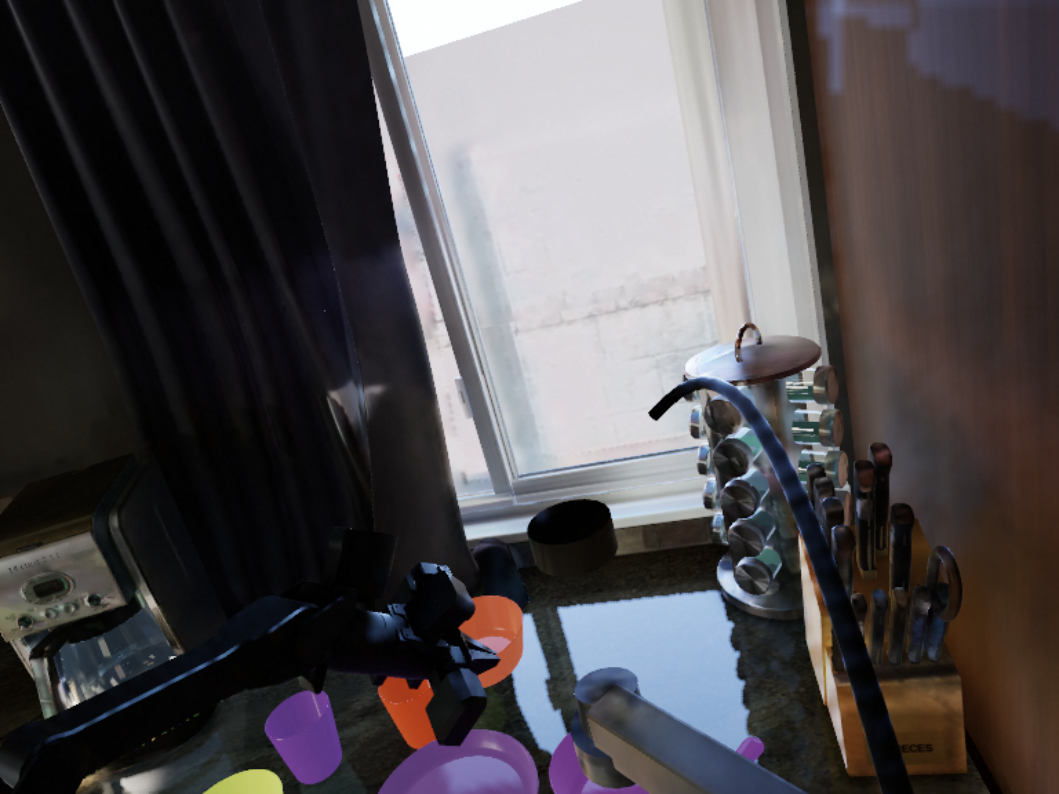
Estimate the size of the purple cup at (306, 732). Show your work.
True size ≈ 10.4 cm
Opposite edges: (288, 697), (328, 776)
Apparent size = √((328 - 288)² + (776 - 697)²) = 89 px
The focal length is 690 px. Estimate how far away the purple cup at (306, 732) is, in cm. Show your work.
Depth = focal length × true size / apparent size = 690 × 10.4 / 89 = 80.6 cm
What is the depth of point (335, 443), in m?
1.033
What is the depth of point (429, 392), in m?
0.967
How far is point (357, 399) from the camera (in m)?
1.041
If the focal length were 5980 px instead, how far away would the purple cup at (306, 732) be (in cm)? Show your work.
Depth = focal length × true size / apparent size = 5980 × 10.4 / 89 = 698.8 cm
